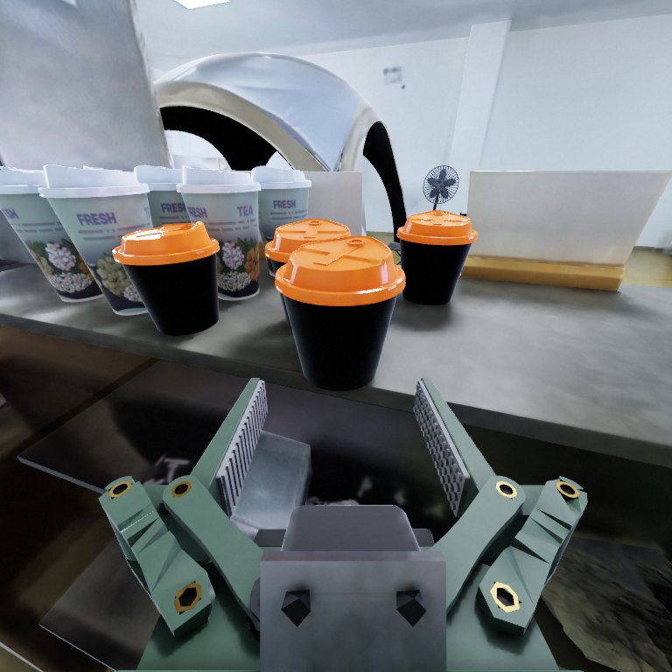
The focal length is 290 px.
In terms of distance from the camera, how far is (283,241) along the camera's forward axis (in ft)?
0.860

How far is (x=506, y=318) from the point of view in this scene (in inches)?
13.33

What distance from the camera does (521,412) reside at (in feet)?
0.678

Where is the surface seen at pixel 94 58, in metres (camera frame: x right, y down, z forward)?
(-0.345, -0.397, 0.421)

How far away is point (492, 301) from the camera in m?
0.381

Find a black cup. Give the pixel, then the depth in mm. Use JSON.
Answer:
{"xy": [172, 288], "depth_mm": 273}

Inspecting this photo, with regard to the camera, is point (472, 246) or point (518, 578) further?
point (472, 246)

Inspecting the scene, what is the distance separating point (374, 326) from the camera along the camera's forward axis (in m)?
0.197

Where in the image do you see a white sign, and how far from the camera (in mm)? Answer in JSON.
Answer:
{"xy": [582, 222], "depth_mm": 396}

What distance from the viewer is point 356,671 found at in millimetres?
43

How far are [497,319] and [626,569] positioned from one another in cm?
36.5

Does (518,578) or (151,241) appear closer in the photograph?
(518,578)

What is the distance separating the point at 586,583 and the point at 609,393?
0.302 meters

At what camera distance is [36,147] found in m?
0.376

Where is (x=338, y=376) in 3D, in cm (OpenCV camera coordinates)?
(0.2, 3.0, 21.6)

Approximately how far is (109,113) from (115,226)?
306 millimetres

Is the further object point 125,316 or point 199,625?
point 125,316

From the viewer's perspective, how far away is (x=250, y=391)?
156 mm

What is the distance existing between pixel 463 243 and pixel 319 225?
15.7 centimetres
